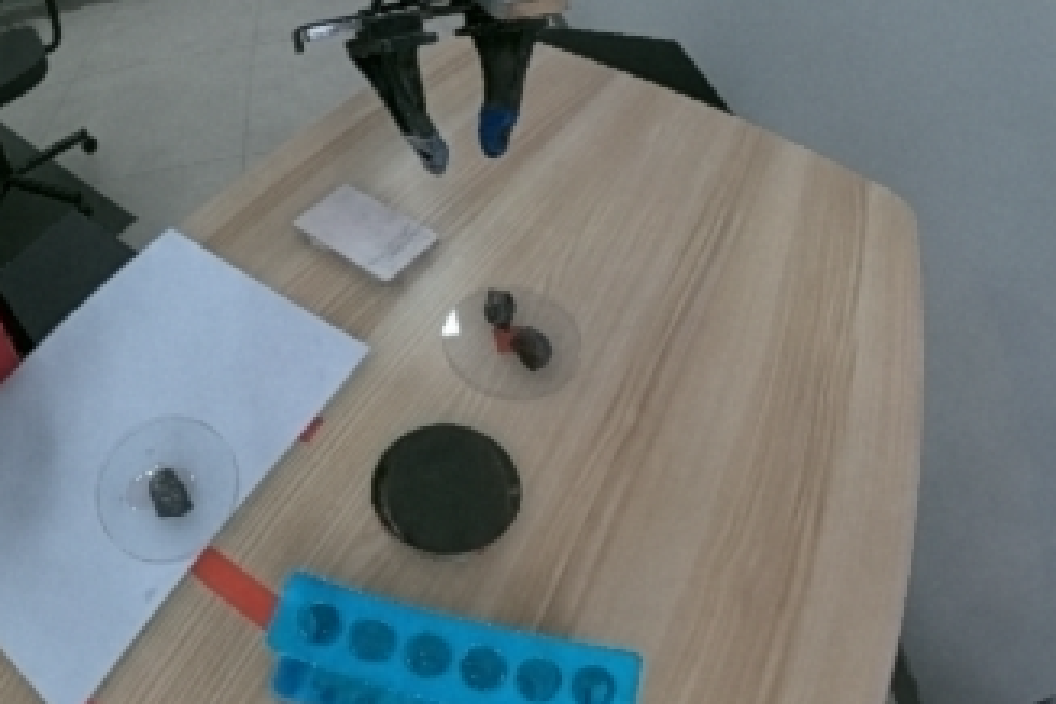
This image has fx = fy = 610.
Given the white paper sheet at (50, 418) and the blue test tube rack at (392, 660), the farther one from the lens is the white paper sheet.
A gripper closing on the petri dish at (450, 505) needs an opening of about 8.9 cm.
The petri dish at (450, 505) and the white paper sheet at (50, 418) are 27.1 cm apart.
